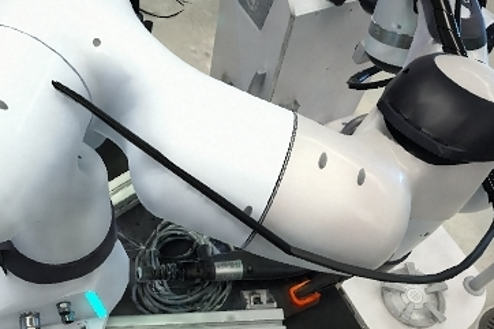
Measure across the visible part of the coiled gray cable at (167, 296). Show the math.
Physical span ≈ 12.8 cm
Edges: (132, 296), (226, 296)
Apparent span = 226 - 132 = 94 px
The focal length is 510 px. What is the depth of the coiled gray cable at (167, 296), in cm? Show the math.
Distance from the camera = focal length × physical span / apparent span = 510 × 12.8 / 94 = 69.4 cm
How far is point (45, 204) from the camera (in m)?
0.356
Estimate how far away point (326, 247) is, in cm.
35.0
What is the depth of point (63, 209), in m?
0.406
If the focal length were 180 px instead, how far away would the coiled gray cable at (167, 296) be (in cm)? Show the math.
Distance from the camera = focal length × physical span / apparent span = 180 × 12.8 / 94 = 24.5 cm
